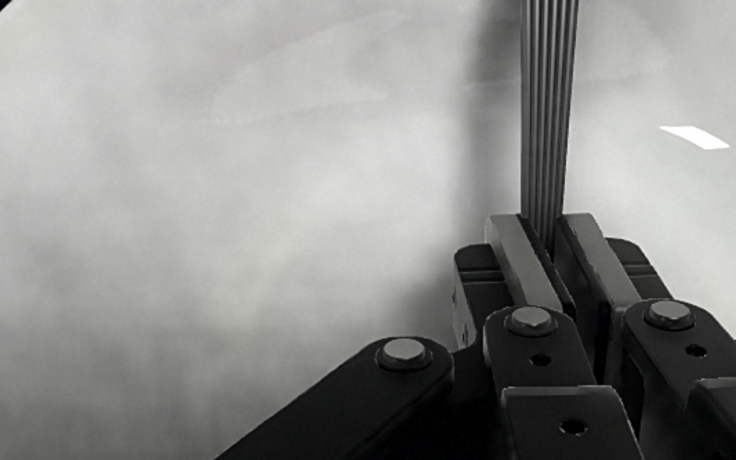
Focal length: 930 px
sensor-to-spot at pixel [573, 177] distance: 19.0 centimeters
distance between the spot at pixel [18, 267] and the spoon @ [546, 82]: 9.4 centimeters
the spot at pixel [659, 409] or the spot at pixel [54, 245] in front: The spot at pixel [659, 409]
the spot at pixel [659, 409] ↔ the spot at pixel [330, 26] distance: 8.7 centimeters
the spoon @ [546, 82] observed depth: 15.1 centimeters
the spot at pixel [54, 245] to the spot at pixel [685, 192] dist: 12.3 centimeters
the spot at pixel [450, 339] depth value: 19.4 centimeters
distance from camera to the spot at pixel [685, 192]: 19.1 centimeters
